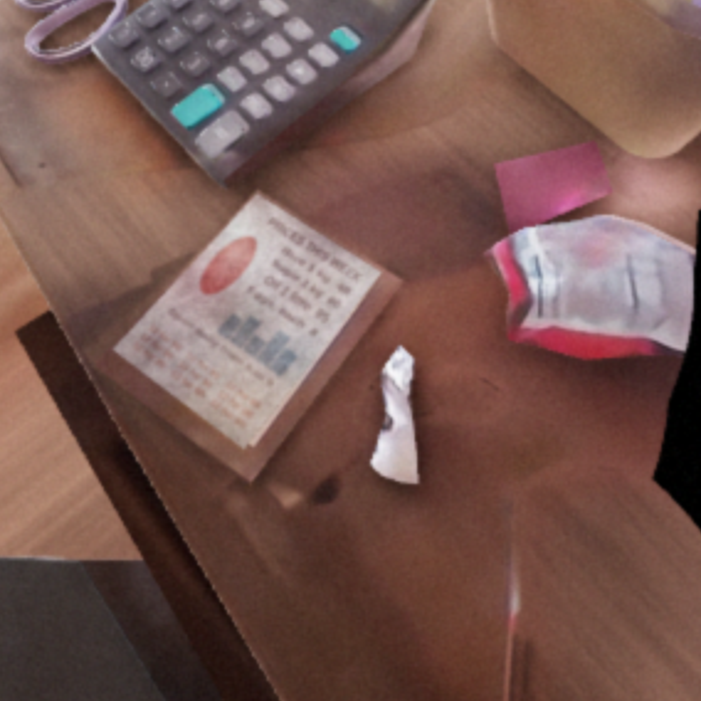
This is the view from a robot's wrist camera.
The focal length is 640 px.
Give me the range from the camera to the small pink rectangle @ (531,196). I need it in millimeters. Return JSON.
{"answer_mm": 287}

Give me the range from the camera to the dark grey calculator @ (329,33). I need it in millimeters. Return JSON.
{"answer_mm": 308}

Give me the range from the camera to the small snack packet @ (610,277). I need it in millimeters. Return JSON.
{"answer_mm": 231}

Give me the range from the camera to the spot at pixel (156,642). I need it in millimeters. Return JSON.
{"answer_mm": 783}

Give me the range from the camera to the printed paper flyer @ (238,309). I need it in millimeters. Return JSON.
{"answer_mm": 291}

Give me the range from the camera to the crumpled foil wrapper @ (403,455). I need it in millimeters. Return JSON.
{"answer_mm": 258}

